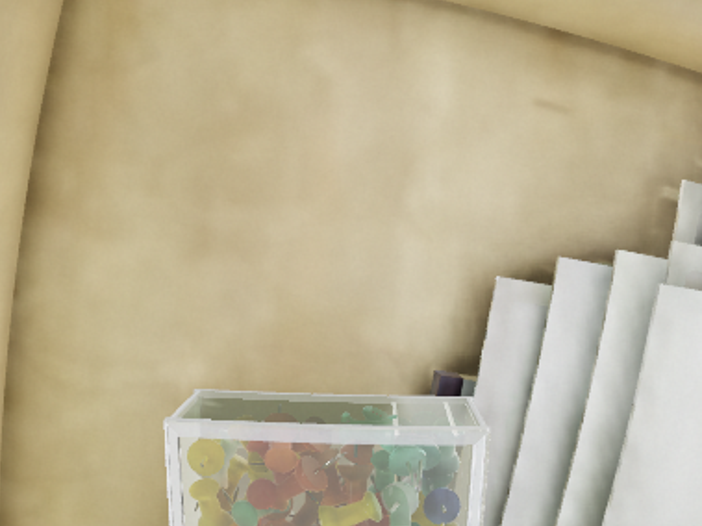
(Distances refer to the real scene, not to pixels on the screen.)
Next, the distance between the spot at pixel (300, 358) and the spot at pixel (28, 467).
Looks like 88 mm.

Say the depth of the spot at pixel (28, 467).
That's 195 mm.

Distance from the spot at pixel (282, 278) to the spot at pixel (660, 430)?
115 mm or so.

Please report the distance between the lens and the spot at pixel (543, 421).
Close to 198 mm.

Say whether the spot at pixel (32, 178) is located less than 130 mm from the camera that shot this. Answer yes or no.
No

